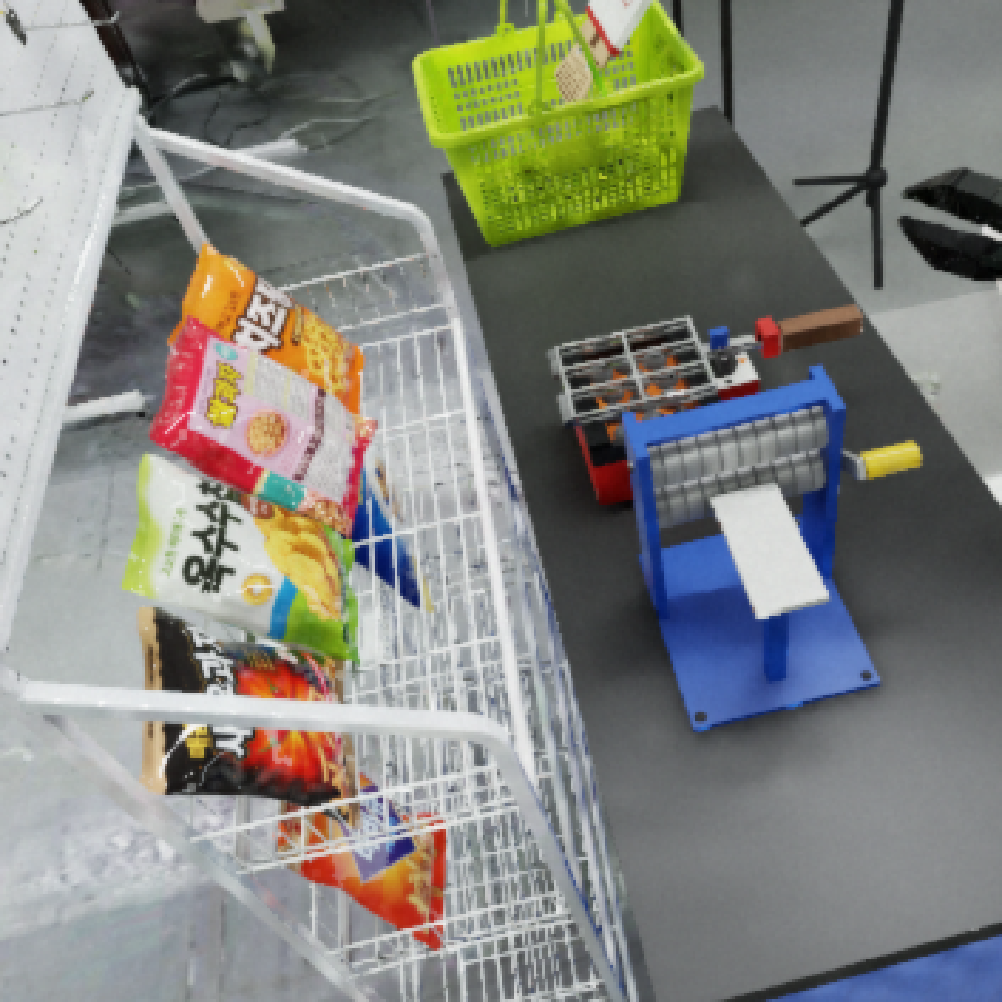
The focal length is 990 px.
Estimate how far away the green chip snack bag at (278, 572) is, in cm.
93.0
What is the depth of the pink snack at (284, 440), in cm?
100.4
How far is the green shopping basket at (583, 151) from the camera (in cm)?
135.7
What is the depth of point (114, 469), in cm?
255.7
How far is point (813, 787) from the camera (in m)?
0.78
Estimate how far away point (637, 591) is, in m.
0.93
